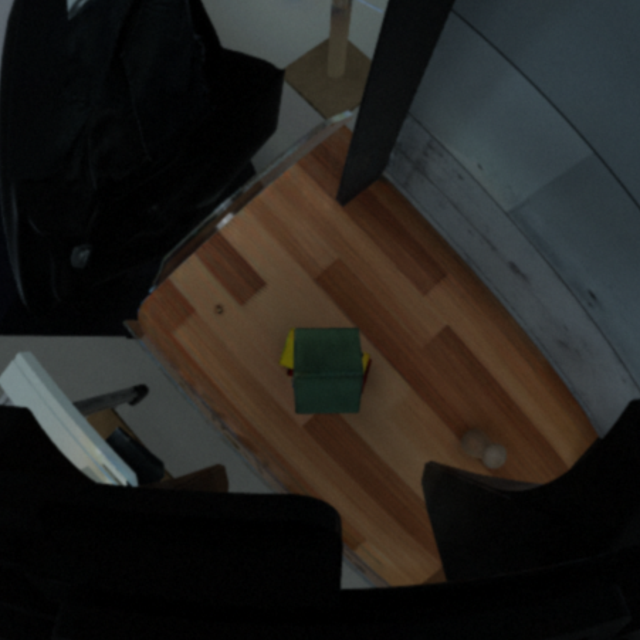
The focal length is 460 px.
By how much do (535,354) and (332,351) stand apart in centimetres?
26.4

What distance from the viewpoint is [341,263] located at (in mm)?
390

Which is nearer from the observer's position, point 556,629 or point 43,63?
point 556,629

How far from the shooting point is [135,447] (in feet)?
1.319

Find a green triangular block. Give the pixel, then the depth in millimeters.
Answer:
(341, 362), 199 millimeters

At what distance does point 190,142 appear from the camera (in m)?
0.493

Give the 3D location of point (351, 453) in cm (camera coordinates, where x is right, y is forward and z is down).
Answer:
(2.6, 38.4, 11.4)

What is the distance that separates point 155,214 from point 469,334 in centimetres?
39.2

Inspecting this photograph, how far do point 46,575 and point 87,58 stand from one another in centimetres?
51.6

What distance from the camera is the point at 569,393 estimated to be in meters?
0.385

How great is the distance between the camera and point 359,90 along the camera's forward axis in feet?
3.041

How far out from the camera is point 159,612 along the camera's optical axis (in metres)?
0.034

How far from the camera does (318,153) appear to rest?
393mm

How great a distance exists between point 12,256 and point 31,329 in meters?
0.127

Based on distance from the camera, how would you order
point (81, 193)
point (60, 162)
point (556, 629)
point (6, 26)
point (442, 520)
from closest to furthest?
1. point (556, 629)
2. point (442, 520)
3. point (60, 162)
4. point (81, 193)
5. point (6, 26)

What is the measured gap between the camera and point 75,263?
42.7cm

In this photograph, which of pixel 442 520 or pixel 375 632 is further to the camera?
pixel 442 520

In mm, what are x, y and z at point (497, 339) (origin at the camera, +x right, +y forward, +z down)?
(156, 387, 18)
